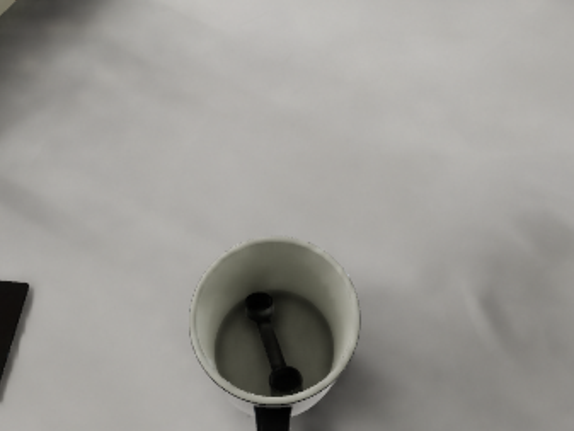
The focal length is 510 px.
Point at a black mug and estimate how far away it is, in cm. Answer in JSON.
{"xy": [230, 356], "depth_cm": 32.6}
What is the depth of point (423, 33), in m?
0.45
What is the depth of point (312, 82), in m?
0.43
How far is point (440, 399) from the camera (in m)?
0.32
